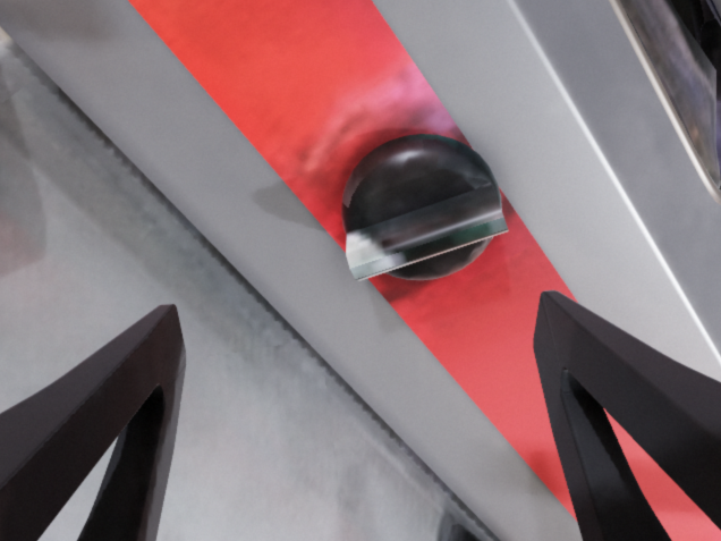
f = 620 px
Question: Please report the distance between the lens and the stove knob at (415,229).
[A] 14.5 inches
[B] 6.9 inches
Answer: B

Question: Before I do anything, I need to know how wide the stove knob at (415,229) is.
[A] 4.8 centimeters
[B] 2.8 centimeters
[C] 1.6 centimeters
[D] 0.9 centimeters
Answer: A

